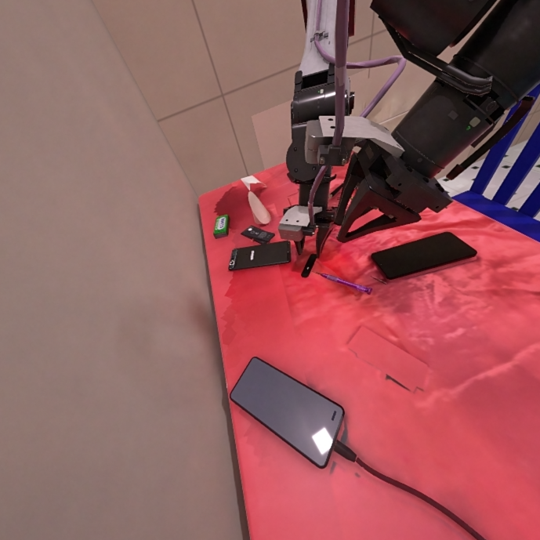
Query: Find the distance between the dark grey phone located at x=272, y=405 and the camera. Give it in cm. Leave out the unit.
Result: 28.5
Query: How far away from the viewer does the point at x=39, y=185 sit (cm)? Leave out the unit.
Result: 17.3
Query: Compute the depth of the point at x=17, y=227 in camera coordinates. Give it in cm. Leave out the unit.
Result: 14.1
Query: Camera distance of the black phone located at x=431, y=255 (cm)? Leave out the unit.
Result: 39.2
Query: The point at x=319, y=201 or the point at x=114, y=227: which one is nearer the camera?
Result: point at x=114, y=227
